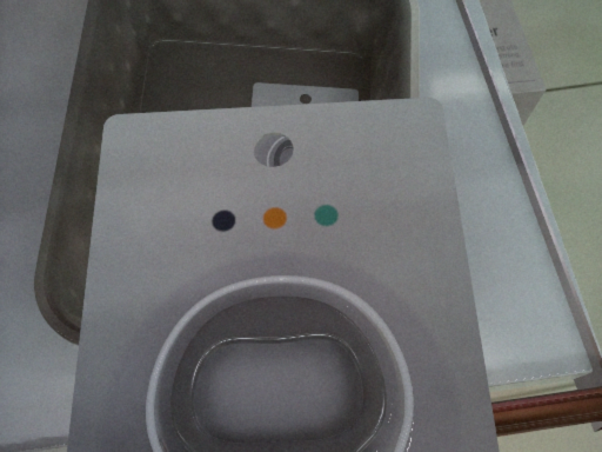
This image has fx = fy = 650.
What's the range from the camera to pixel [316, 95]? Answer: 44.1 centimetres
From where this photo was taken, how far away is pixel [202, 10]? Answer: 43.8 centimetres
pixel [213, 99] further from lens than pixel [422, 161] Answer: Yes
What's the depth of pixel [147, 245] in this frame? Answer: 12.5 centimetres
